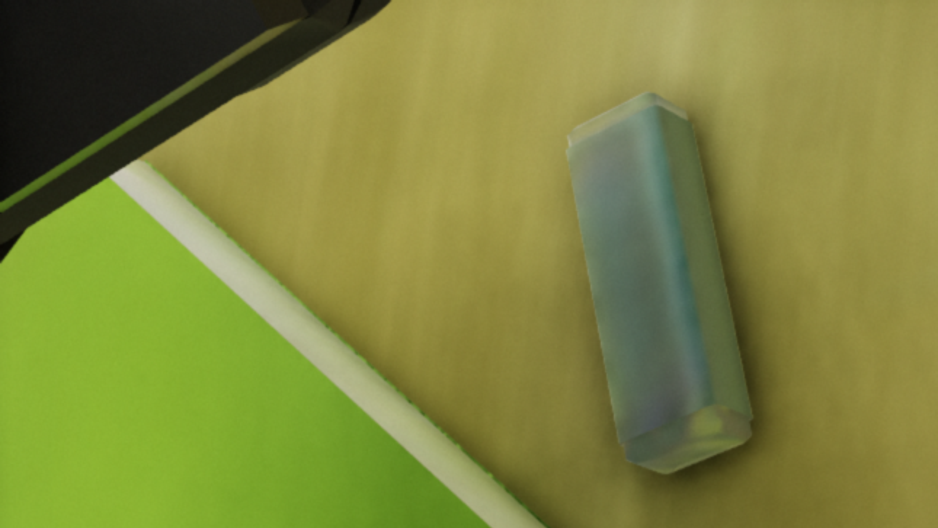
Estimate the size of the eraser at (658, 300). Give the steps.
Physical size ≈ 5.1 cm
Endpoints: (619, 106), (692, 463)
Apparent size = sqrt((692 - 619)^2 + (463 - 106)^2) = 364 px
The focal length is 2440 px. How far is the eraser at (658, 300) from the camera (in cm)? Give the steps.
Distance = focal length * physical size / apparent size = 2440 * 5.1 / 364 = 34.2 cm
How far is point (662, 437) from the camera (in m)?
0.32
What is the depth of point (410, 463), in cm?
33.2
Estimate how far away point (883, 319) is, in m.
0.31
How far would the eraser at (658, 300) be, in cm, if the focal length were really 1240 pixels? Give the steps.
Distance = focal length * physical size / apparent size = 1240 * 5.1 / 364 = 17.4 cm
